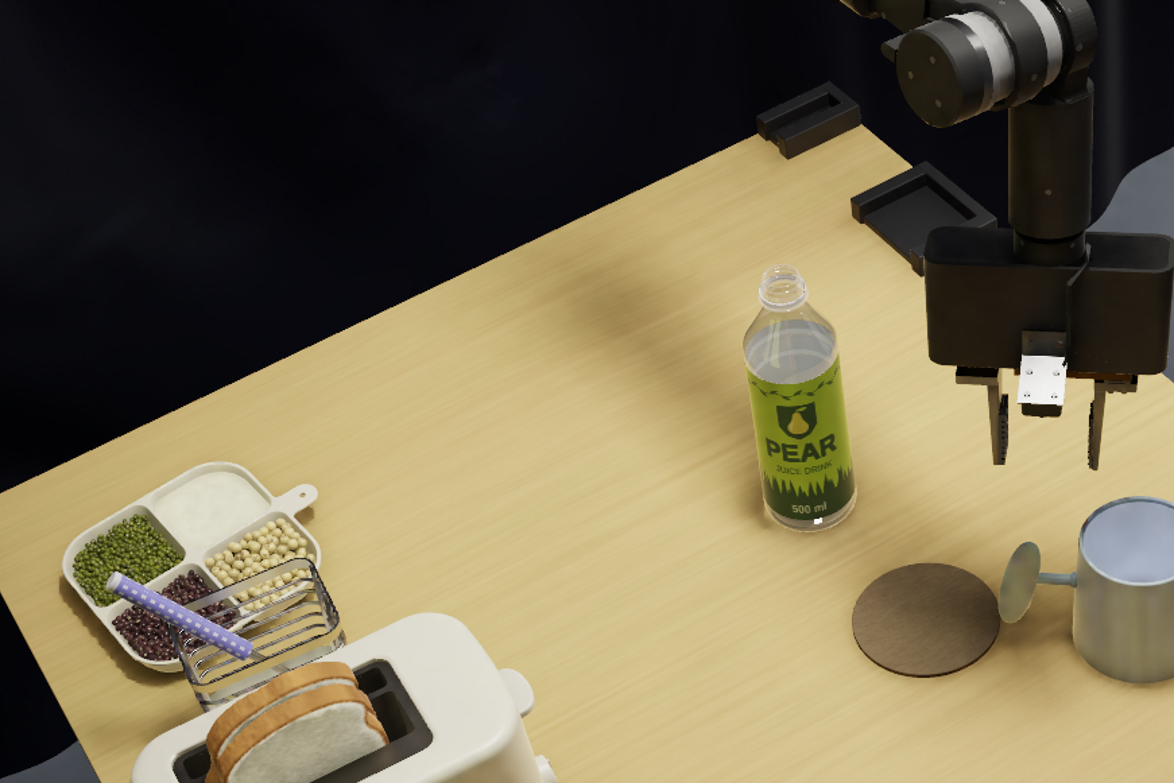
the brown round coaster at (934, 615) measured width = 10 cm
the purple white rod at (170, 607) distance from lens = 155 cm
